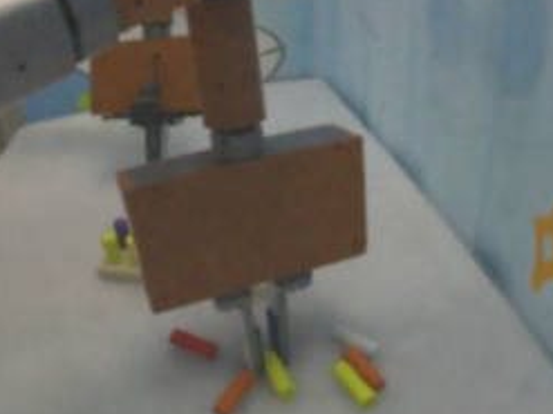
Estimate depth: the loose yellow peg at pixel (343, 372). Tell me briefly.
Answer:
About 39.2 centimeters from the camera.
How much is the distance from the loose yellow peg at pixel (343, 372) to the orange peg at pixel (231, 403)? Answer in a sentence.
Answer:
It comes to 8.7 centimeters.
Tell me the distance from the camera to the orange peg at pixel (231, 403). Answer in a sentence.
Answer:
The camera is 37.3 centimeters from the orange peg at pixel (231, 403).
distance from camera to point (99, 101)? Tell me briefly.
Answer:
Around 62.0 centimeters.
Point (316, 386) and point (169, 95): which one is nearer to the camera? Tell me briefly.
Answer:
Point (316, 386).
